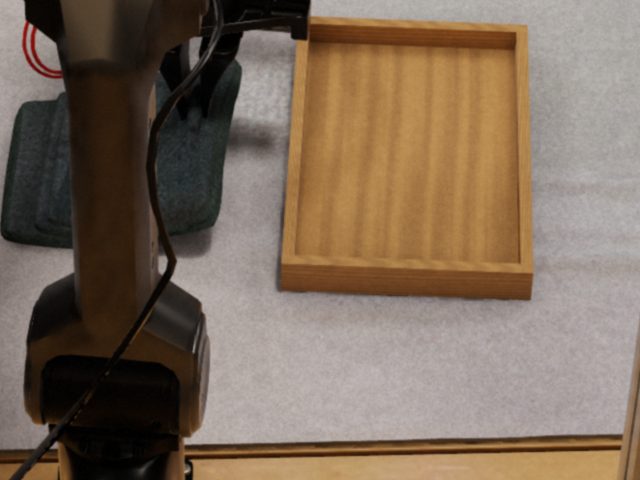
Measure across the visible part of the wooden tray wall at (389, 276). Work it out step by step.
Real size ~ 16.0 cm
Opposite edges: (281, 272), (532, 282)
Apparent size = sqrt((532 - 281)**2 + (282 - 272)**2) = 251 px
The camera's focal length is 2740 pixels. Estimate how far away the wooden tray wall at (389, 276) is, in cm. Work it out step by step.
Distance from the camera = focal length * real size / apparent size = 2740 * 16.0 / 251 = 174.7 cm
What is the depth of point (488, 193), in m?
1.812
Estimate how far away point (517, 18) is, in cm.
195.7
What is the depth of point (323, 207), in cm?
179.6
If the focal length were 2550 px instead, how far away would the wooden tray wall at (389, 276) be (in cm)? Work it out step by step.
Distance from the camera = focal length * real size / apparent size = 2550 * 16.0 / 251 = 162.5 cm
